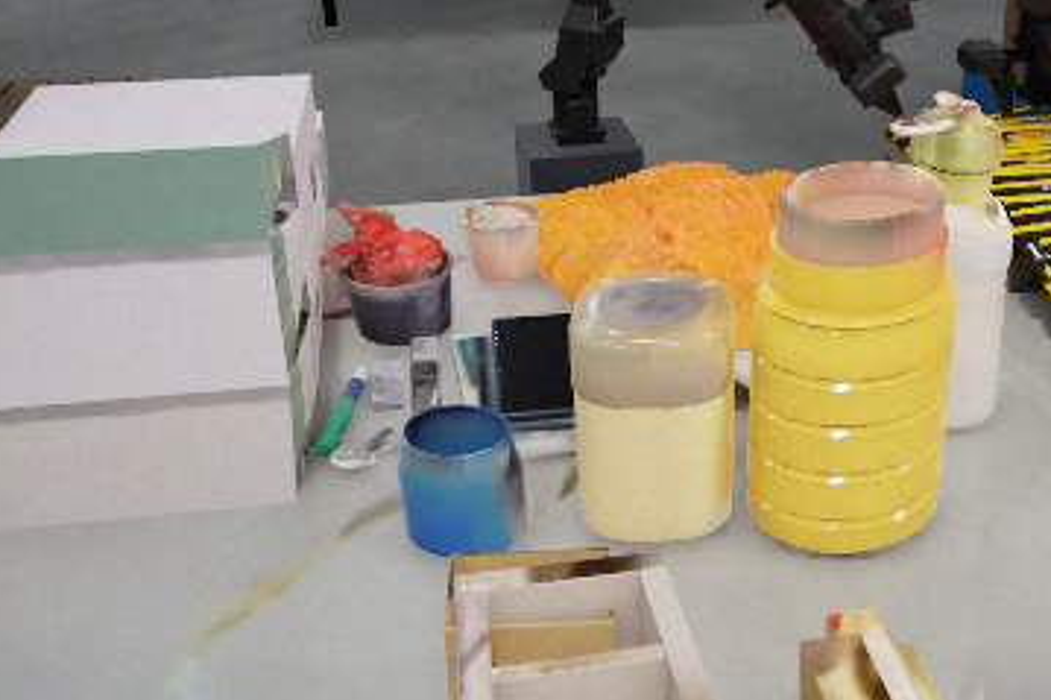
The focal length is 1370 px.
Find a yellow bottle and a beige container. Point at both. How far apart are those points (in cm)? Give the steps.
Yellow bottle: pixel (879, 420), depth ≈ 88.4 cm
Beige container: pixel (666, 414), depth ≈ 89.1 cm
Difference in the image plane ≈ 13.8 cm
Depth difference = 89.1 − 88.4 = 0.7 cm
Total distance = √(difference in the image plane² + depth difference²) = √(13.8² + 0.7²) = 13.8 cm
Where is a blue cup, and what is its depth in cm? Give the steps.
Pixel: (466, 464)
Edge pixels: (401, 487), (523, 472)
Apparent size = √((523 − 401)² + (487 − 472)²) = 123 px
Real size ≈ 8.0 cm
Depth = focal length × real size / apparent size = 1370 × 8.0 / 123 = 89.1 cm
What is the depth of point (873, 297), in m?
0.861
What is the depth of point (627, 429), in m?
0.896
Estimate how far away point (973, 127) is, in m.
0.995
